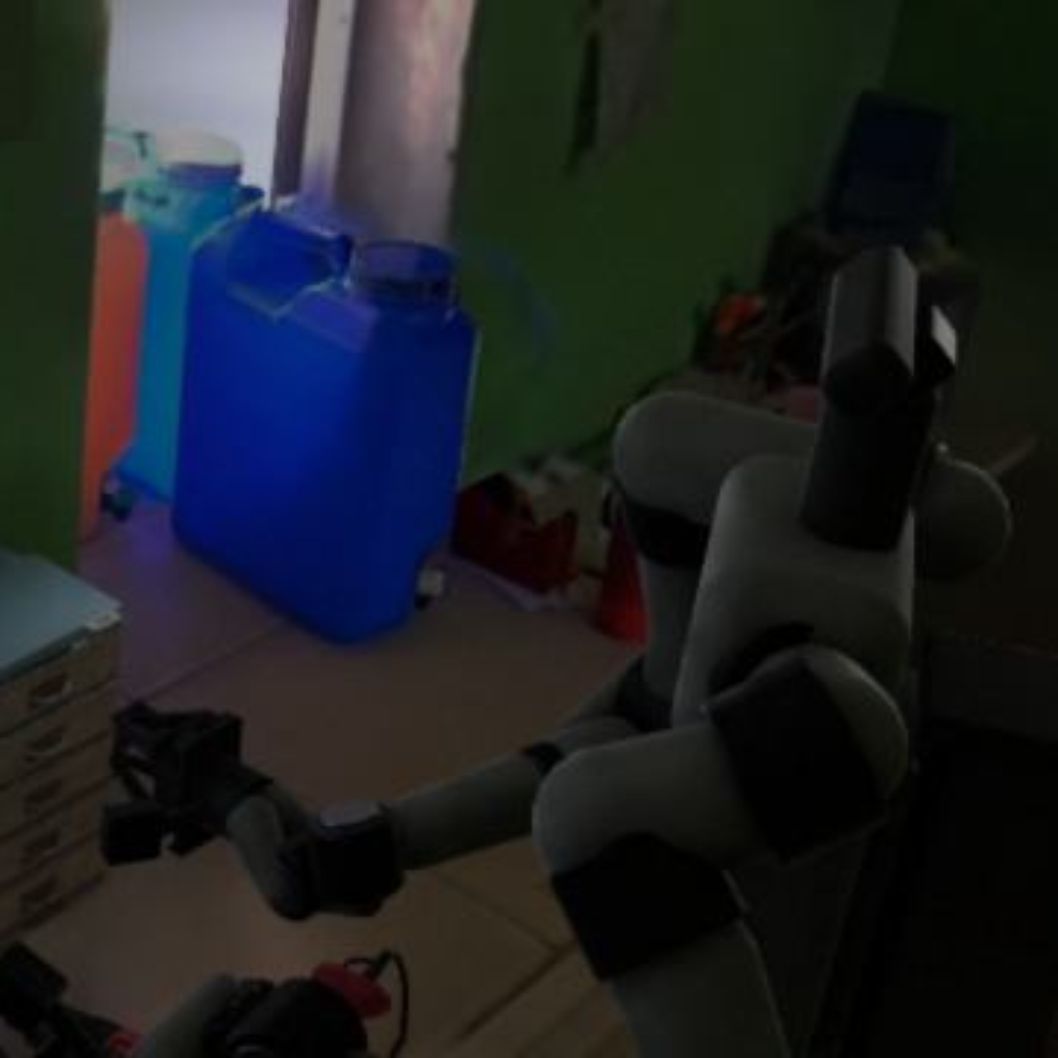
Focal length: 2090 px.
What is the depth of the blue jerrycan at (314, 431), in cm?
223.6
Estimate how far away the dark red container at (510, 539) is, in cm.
250.8
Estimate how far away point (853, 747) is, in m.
1.05
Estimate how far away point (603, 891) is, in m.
1.07
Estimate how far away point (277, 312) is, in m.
2.19
